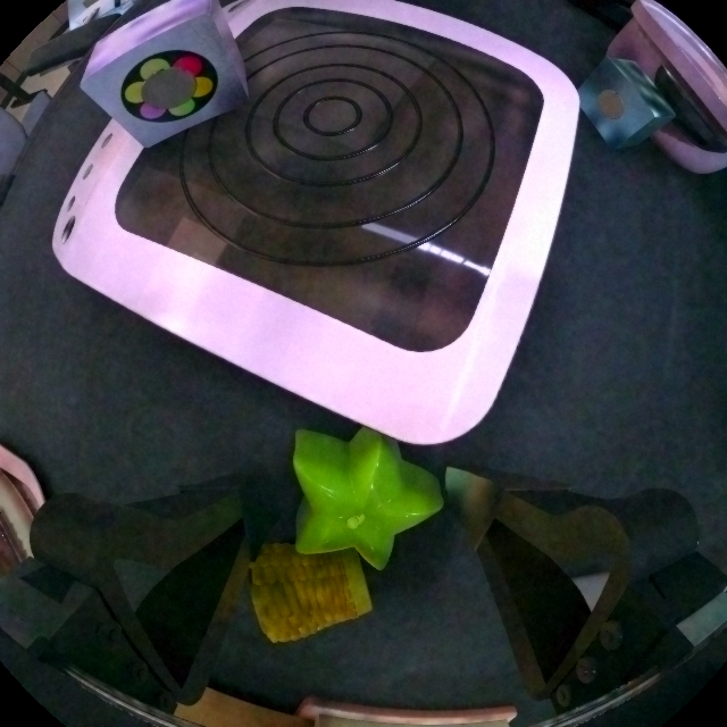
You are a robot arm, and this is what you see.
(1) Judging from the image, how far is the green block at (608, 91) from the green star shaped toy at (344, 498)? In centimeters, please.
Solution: 20.6
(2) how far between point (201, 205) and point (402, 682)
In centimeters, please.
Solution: 23.3
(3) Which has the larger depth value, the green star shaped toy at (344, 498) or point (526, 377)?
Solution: point (526, 377)
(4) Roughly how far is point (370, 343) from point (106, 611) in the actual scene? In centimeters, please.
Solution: 7.6
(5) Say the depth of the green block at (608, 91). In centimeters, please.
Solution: 8.3
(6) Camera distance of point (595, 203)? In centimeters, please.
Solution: 10.8
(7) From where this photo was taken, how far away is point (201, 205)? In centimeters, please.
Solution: 7.3
